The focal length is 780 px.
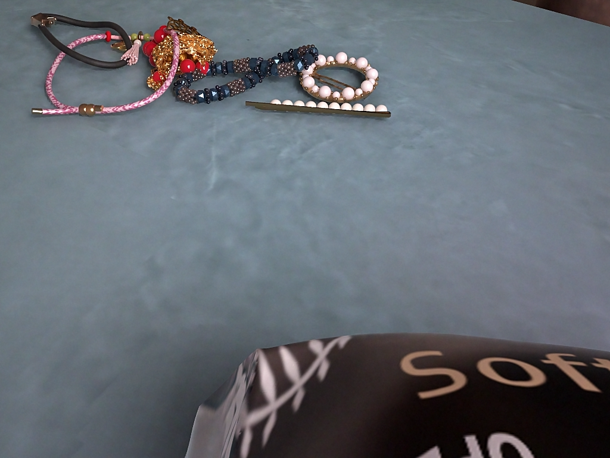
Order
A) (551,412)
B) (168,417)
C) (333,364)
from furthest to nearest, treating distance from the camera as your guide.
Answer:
(168,417) > (333,364) > (551,412)

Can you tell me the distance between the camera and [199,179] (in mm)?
330

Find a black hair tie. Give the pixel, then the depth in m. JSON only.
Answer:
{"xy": [49, 19], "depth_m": 0.409}

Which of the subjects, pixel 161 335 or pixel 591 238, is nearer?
pixel 161 335

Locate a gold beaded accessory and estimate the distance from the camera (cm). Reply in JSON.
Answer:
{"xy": [198, 55], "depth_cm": 38.3}

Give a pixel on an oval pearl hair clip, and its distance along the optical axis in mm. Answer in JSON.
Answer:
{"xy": [352, 97], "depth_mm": 369}

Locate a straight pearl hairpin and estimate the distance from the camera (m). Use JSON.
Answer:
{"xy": [275, 106], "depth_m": 0.364}

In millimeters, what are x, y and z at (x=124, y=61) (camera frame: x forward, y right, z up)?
(394, -91, 84)

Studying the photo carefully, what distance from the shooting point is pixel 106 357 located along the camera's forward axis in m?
0.258

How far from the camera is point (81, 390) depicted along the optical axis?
9.77 inches

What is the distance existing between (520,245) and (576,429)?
184 millimetres

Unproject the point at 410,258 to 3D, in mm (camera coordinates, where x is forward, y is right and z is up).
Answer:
(297, 40, -11)

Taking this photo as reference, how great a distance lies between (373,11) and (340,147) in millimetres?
136

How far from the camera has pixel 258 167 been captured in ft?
1.106

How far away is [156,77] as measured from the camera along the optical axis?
0.376 m

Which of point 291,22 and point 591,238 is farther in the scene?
point 291,22

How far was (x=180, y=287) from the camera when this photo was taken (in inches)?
11.13

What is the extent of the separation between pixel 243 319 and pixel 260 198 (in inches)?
2.60

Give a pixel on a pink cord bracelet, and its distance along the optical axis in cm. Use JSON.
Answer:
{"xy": [87, 108], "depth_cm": 35.7}

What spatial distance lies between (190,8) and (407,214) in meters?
0.207

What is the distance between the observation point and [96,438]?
0.236 meters

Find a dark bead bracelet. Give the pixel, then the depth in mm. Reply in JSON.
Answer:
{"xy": [286, 69], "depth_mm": 376}

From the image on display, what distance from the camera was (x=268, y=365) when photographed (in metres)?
0.172
